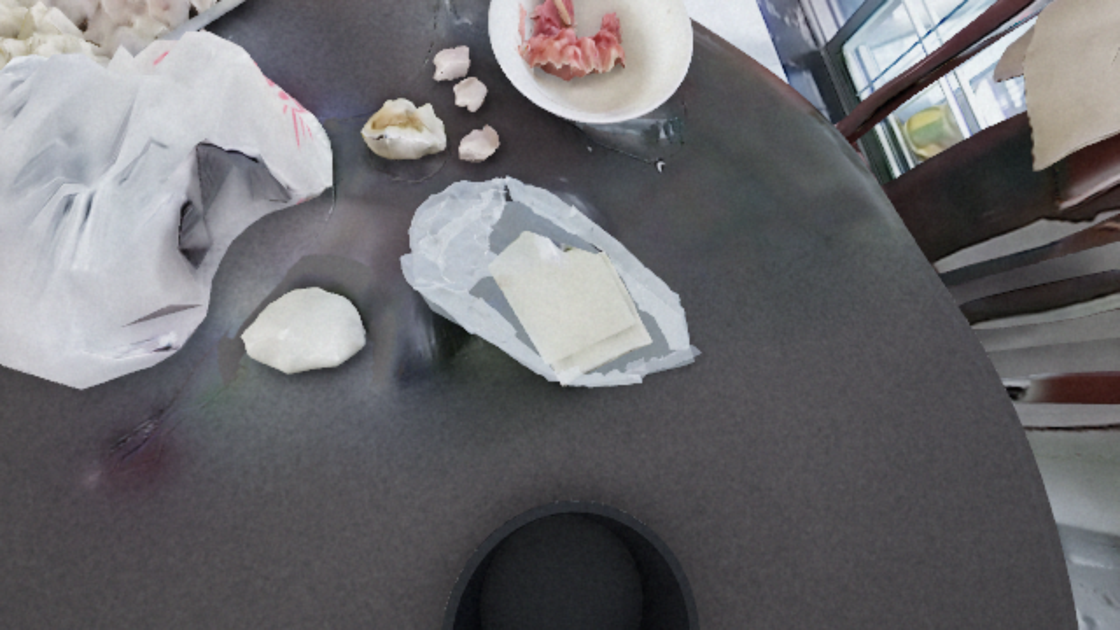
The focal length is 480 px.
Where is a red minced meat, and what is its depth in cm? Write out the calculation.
Pixel: (583, 56)
Edges: (521, 41), (622, 41)
Apparent size = 622 − 521 = 101 px
Actual size ≈ 9.9 cm
Depth = focal length × actual size / apparent size = 480 × 9.9 / 101 = 47.0 cm
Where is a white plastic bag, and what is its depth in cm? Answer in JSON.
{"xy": [160, 188], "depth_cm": 32.0}
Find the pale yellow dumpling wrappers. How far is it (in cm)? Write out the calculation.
Pixel: (539, 275)
Edges: (525, 231), (593, 343)
Apparent size = √((593 − 525)² + (343 − 231)²) = 131 px
Actual size ≈ 11.1 cm
Depth = focal length × actual size / apparent size = 480 × 11.1 / 131 = 40.7 cm
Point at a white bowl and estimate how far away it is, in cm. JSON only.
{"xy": [648, 27], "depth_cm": 44.9}
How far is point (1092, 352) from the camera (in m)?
1.008
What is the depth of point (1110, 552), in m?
1.071
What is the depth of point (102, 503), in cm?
35.7
